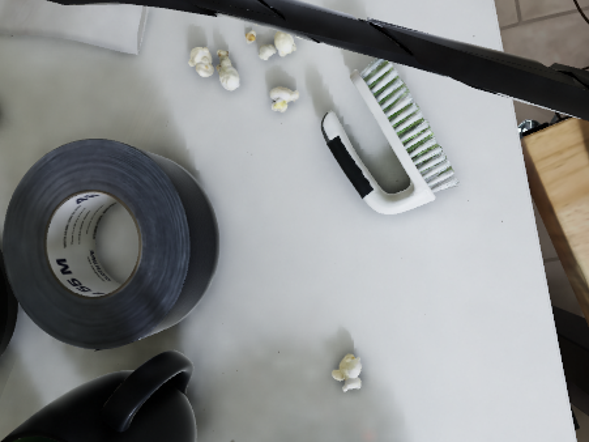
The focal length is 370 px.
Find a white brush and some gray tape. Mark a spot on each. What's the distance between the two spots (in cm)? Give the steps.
White brush: pixel (384, 89), depth ≈ 25.5 cm
Gray tape: pixel (76, 285), depth ≈ 27.9 cm
Gap across the image ≈ 26.9 cm
Depth gap = 27.9 − 25.5 = 2.4 cm
Straight-line distance = √(gap across the image² + depth gap²) = √(26.9² + 2.4²) = 27.0 cm
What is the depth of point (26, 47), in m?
0.330
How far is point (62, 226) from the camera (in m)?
0.284
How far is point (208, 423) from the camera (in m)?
0.305
